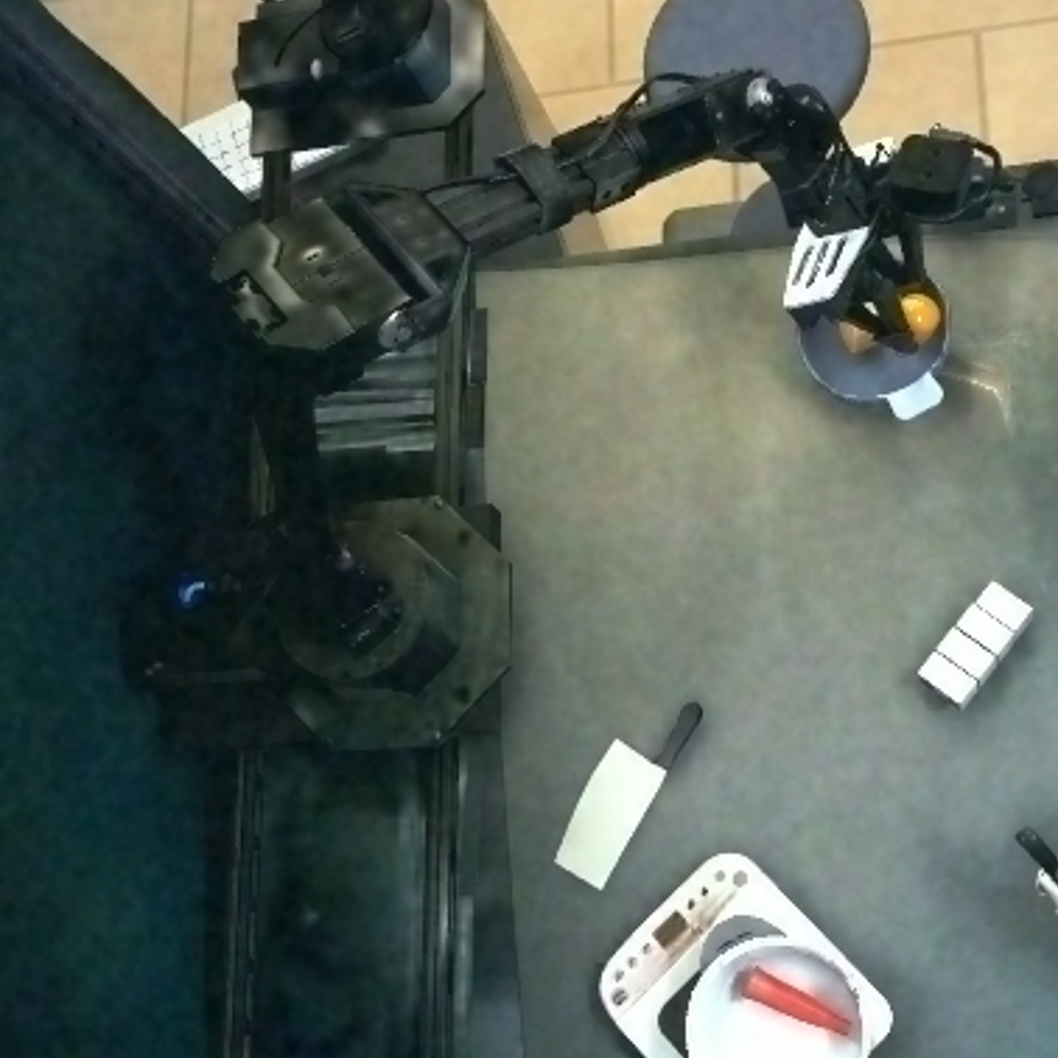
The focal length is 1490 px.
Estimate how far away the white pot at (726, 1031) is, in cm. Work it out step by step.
Actual size ≈ 12.6 cm
Edges: (689, 1010), (870, 1052)
Size in pixels = sqrt((870 - 689)^2 + (1052 - 1010)^2) = 186 px
Depth = focal length * actual size / size in pixels = 1490 * 12.6 / 186 = 100.9 cm
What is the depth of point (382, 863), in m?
1.195
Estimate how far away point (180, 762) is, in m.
1.267
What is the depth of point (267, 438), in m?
0.925
